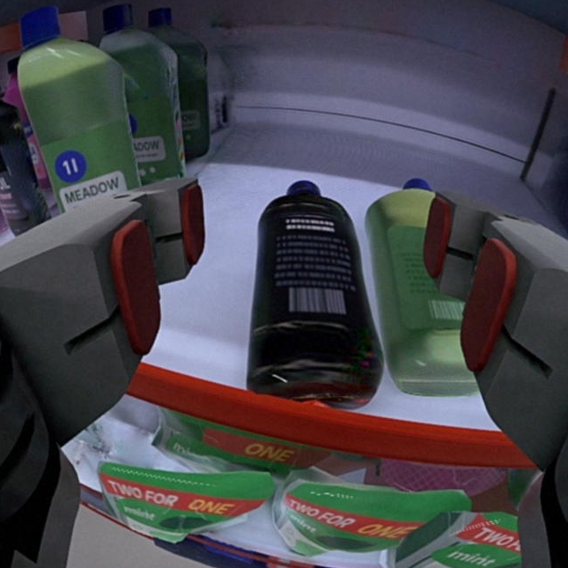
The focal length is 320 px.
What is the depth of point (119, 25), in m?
0.18
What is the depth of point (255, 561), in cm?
44.0
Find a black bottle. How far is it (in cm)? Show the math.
Position in the image: (300, 253)
Edge pixels: (252, 294), (369, 304)
Span in the image = sqrt((369 - 252)**2 + (304 - 294)**2) = 117 px
True span ~ 6.5 cm
Depth = focal length * true span / span in the image = 320 * 6.5 / 117 = 17.8 cm
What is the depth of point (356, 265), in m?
0.19
